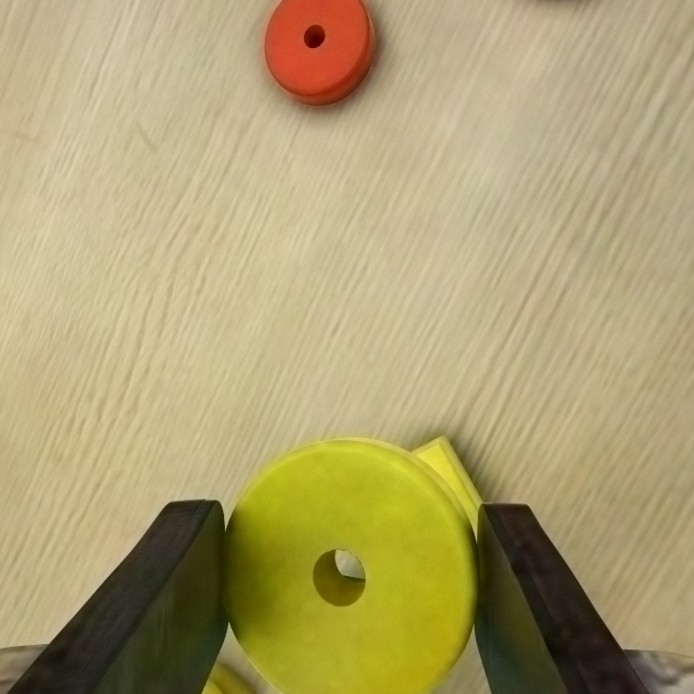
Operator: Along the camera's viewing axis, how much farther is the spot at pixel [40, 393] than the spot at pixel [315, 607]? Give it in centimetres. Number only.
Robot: 15.1
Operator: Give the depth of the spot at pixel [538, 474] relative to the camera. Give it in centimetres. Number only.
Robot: 15.8
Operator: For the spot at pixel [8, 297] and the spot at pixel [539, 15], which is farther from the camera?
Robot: spot at pixel [8, 297]
